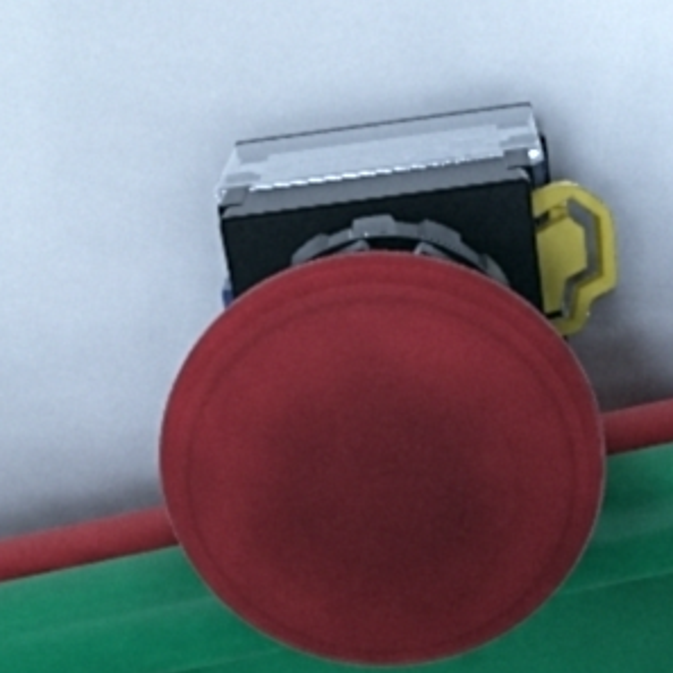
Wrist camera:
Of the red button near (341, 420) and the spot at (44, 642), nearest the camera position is the red button near (341, 420).
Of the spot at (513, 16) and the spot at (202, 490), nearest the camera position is the spot at (202, 490).
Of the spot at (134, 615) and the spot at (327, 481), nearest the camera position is the spot at (327, 481).
